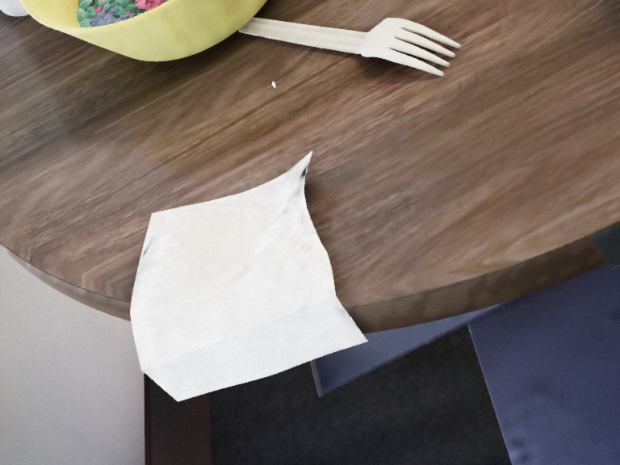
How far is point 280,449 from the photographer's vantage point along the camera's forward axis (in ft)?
8.225

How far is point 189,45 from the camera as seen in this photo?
4.009 ft

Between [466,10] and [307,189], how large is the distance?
0.128 meters

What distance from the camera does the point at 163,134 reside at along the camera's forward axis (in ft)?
3.990

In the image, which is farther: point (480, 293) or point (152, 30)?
point (152, 30)

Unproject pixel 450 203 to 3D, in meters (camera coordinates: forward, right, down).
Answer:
(1.080, 0.069, -0.014)

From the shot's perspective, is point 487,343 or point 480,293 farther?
point 487,343

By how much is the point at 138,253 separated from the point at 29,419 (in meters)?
1.043

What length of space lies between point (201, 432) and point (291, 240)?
146.6 cm

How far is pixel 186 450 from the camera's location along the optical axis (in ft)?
8.163

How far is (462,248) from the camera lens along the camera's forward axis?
1.059m

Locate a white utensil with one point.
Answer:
[386,39]

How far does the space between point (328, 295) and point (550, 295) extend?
1.796 ft

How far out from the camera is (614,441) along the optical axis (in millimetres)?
1490

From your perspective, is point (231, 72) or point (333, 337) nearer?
point (333, 337)

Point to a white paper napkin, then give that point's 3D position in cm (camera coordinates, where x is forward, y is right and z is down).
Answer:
(253, 259), at (111.4, -2.9, 1.4)

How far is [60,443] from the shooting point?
7.290 ft

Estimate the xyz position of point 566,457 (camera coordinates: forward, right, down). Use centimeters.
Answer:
(150.1, 17.5, 15.3)

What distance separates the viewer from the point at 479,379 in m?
2.432
